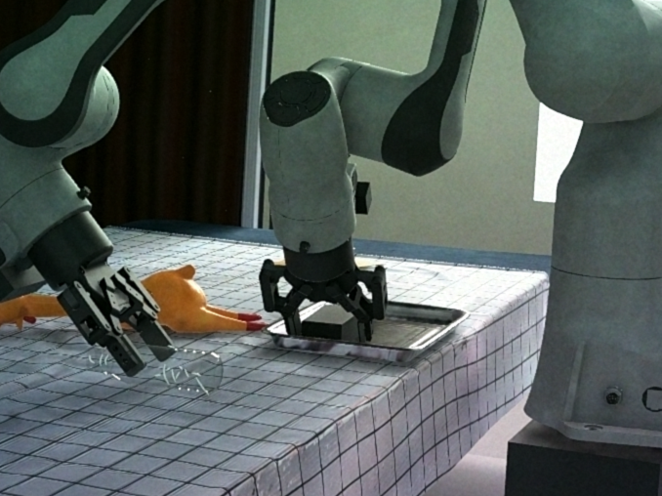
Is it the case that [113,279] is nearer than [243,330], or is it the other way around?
[113,279]

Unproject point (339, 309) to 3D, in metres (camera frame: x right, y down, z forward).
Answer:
(0.010, 0.070, 1.912)

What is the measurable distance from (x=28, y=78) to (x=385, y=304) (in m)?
0.499

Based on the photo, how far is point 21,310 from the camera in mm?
1863

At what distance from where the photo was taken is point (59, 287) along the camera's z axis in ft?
5.364

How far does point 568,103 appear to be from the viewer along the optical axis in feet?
4.624

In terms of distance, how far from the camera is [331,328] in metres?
1.832

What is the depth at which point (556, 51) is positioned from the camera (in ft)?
4.590

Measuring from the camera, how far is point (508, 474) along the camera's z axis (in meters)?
1.523

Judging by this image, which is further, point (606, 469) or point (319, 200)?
point (319, 200)

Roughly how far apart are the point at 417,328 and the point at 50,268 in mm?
522

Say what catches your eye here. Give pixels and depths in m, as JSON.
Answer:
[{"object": "rubber chicken", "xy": [183, 292], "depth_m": 1.888}, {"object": "tray", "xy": [390, 337], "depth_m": 1.921}]

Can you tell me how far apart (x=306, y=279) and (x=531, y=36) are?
0.444 metres

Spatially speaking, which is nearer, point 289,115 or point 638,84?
point 638,84

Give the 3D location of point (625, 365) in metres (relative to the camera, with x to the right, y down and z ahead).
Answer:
(0.262, 0.105, 1.475)

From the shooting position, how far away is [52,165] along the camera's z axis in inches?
64.52

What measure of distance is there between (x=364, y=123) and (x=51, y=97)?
0.334 metres

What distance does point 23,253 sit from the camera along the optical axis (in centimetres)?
164.2
